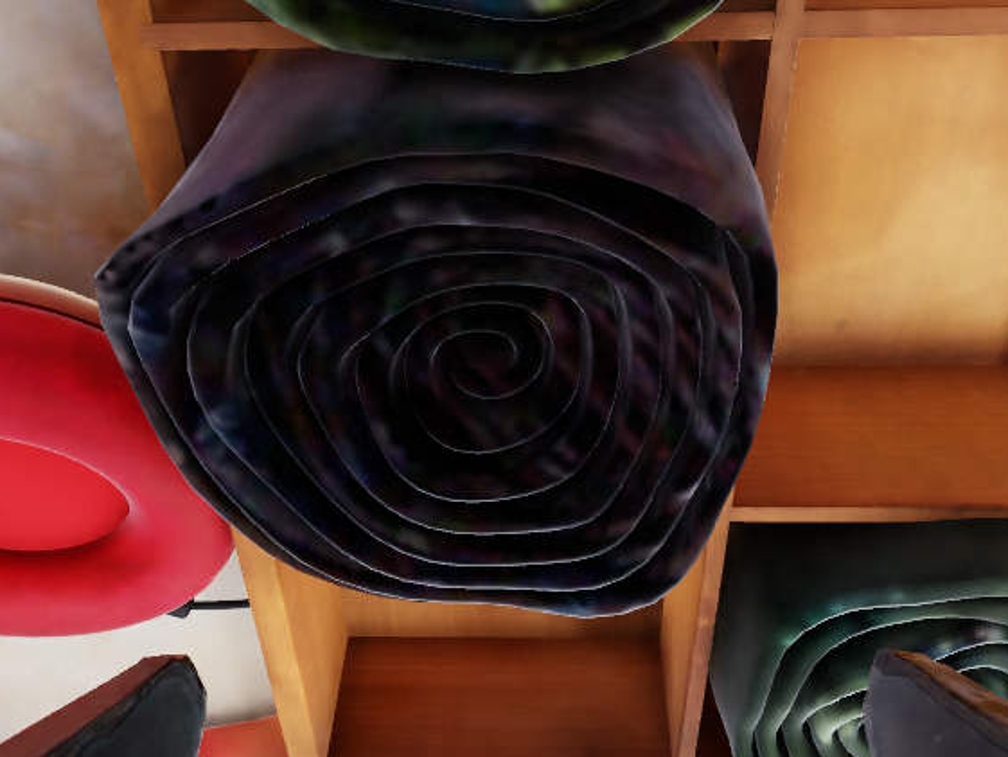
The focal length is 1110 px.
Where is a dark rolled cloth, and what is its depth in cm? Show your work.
Pixel: (482, 232)
Opposite edges: (108, 337), (776, 327)
Apparent size = sqrt((776 - 108)**2 + (337 - 327)**2) = 668 px
True size ~ 8.9 cm
Depth = focal length * true size / apparent size = 1110 * 8.9 / 668 = 14.8 cm
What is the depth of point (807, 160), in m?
0.20
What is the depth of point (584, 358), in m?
0.17
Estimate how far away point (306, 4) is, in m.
0.13
